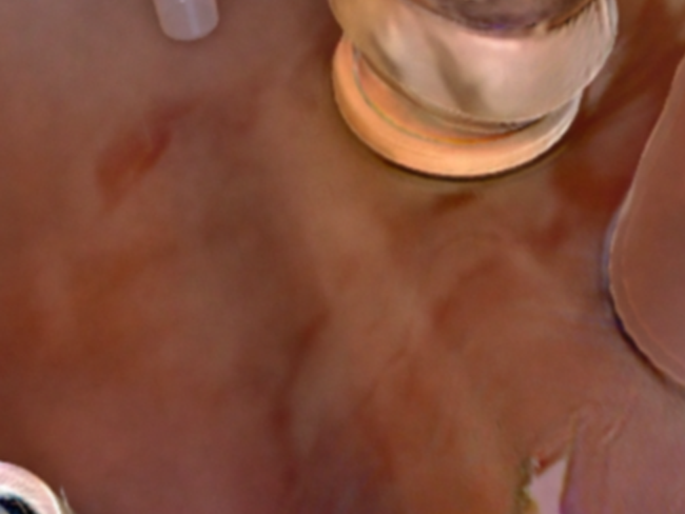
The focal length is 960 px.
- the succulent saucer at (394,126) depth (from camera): 11.6 inches
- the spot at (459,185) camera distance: 11.4 inches
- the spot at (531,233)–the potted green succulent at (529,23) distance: 2.4 inches
